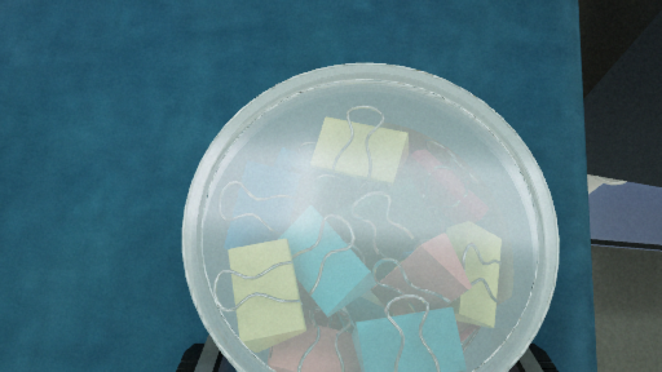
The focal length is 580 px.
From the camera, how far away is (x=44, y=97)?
0.255 metres

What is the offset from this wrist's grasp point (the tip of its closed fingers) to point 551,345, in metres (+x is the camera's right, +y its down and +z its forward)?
(0.073, 0.007, 0.025)

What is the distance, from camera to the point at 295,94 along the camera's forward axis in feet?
0.565

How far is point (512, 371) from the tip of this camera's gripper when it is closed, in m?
0.051

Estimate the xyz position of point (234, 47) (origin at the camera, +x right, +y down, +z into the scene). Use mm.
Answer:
(-44, -63, 265)

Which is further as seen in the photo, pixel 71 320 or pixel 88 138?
pixel 88 138

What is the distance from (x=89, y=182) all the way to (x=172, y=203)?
0.119 ft

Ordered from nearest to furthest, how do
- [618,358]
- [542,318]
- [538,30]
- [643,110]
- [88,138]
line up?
[542,318] < [88,138] < [538,30] < [643,110] < [618,358]

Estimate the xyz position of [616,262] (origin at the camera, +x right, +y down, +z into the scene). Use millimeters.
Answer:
(484, 130, 989)

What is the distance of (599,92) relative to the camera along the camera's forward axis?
0.461 meters

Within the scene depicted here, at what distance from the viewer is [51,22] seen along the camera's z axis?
268 mm

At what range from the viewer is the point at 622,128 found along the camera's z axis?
1.659ft

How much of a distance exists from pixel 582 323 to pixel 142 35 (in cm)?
22.4

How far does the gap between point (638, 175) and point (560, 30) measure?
37.7 centimetres

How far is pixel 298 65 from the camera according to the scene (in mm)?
262

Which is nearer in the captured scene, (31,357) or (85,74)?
(31,357)

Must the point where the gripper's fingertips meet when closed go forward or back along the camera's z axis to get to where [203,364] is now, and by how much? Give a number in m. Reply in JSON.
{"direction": "back", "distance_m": 0.032}

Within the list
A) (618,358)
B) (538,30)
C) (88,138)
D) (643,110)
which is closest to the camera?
(88,138)

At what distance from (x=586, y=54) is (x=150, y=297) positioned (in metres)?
0.415

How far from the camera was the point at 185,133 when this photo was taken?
0.250m

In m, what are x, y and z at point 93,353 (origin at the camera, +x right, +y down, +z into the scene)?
(-0.089, 0.063, 0.219)

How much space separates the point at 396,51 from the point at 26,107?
0.541 feet

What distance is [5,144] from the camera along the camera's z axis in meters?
0.248

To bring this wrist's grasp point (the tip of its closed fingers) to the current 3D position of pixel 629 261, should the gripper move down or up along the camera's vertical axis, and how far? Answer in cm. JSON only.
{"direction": "down", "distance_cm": 7.4}

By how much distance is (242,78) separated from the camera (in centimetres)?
26.0

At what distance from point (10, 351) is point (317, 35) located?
18.1 cm

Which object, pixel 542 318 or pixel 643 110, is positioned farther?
pixel 643 110
